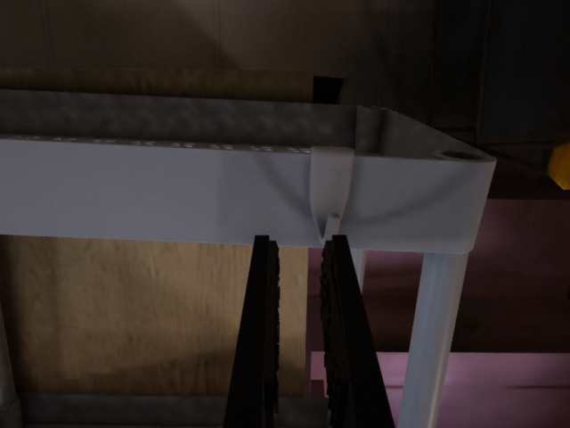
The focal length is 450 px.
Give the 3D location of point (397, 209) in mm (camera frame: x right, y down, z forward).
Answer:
(41, -2, 163)

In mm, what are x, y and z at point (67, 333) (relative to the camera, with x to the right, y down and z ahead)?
(-198, 109, 405)

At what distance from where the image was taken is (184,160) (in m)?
0.16

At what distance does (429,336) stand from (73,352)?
1.145 feet

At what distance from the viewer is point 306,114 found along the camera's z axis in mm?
342

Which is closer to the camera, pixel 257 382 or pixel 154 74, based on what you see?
pixel 257 382

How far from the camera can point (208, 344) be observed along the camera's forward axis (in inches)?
16.19

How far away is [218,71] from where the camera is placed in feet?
1.12

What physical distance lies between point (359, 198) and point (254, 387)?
0.287 feet

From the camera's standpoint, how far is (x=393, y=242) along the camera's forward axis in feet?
0.55

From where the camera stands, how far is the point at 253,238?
0.548 feet

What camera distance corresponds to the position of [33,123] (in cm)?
34.0

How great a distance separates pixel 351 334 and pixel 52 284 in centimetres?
36.4

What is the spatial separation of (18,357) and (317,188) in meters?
0.39

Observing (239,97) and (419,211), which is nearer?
(419,211)

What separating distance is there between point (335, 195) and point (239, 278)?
24.9cm

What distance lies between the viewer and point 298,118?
13.49 inches

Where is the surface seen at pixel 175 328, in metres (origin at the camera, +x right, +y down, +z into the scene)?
(-0.099, 0.104, 0.406)

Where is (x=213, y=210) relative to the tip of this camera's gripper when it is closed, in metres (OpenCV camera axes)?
(-0.031, -0.018, 0.026)

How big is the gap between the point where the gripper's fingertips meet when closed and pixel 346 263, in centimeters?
2.1

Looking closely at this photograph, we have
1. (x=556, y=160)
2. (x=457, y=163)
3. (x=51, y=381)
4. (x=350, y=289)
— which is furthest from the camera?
(x=556, y=160)

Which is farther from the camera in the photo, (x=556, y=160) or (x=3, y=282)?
(x=556, y=160)

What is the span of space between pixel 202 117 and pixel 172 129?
2.5cm

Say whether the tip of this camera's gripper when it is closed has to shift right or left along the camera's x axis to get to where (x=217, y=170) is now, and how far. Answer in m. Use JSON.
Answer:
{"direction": "left", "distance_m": 0.028}

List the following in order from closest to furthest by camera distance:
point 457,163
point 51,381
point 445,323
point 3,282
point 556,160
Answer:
1. point 457,163
2. point 445,323
3. point 3,282
4. point 51,381
5. point 556,160

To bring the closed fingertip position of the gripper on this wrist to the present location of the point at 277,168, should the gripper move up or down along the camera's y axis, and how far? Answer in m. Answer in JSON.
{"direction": "up", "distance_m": 0.033}

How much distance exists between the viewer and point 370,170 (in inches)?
6.21
